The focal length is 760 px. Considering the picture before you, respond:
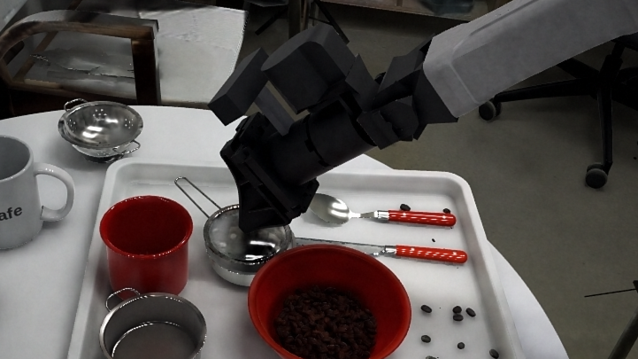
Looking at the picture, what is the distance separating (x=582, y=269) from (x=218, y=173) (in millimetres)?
1324

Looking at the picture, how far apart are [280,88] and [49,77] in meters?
1.130

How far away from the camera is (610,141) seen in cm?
221.7

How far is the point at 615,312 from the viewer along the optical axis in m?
1.846

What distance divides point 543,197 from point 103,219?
1.648m

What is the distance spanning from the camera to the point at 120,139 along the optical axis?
38.91 inches

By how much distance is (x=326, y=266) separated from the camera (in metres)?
0.813

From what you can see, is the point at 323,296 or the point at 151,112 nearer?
the point at 323,296

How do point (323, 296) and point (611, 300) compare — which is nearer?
point (323, 296)

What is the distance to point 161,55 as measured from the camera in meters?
1.766

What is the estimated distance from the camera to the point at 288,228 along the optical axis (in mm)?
844

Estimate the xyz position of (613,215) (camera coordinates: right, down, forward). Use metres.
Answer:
(0.848, 0.104, 2.136)

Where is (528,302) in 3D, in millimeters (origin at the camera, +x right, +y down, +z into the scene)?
(243, 143, 861)

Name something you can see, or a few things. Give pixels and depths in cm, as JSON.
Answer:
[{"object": "small steel pot", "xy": [174, 339], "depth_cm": 75.9}, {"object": "red bowl", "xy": [374, 280], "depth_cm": 79.9}, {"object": "steel colander", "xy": [120, 135], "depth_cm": 99.3}, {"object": "red mug", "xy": [153, 242], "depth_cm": 83.7}]

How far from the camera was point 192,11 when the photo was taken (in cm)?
193.7

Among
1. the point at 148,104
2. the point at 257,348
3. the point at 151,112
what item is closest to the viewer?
the point at 257,348

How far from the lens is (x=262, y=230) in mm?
829

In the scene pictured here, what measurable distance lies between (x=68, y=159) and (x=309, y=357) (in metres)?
0.426
